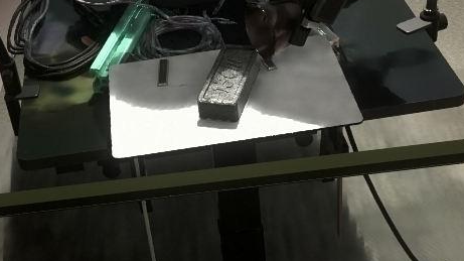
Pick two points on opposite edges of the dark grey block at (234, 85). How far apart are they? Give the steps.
Physical span ≈ 5.6 cm
Edge pixels: (208, 75), (250, 92)
Span in the image = √((250 - 208)² + (92 - 75)²) = 45 px
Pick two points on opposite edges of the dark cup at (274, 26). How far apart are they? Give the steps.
Physical span ≈ 6.4 cm
Edge pixels: (272, 1), (277, 54)
Span in the image = √((277 - 272)² + (54 - 1)²) = 53 px
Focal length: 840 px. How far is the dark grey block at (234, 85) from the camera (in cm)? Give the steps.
Distance from the camera = focal length × physical span / span in the image = 840 × 5.6 / 45 = 104.5 cm
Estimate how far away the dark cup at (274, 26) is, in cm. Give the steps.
Distance from the camera = focal length × physical span / span in the image = 840 × 6.4 / 53 = 101.4 cm
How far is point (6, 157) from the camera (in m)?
2.387
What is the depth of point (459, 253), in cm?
188.3
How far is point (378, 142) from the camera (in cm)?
225.1
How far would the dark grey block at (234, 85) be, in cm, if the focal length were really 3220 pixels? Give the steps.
Distance from the camera = focal length × physical span / span in the image = 3220 × 5.6 / 45 = 400.7 cm
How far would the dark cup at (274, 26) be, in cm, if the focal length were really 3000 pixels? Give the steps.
Distance from the camera = focal length × physical span / span in the image = 3000 × 6.4 / 53 = 362.3 cm
